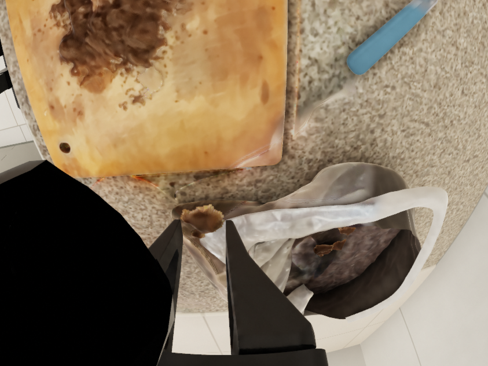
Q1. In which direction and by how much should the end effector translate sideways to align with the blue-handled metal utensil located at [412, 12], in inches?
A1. 6.1 in to the right.

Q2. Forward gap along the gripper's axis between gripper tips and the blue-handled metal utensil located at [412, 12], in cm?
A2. 8.9 cm.

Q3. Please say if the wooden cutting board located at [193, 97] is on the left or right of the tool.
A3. Left.

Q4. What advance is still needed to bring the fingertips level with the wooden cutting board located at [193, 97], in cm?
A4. 9.2 cm.

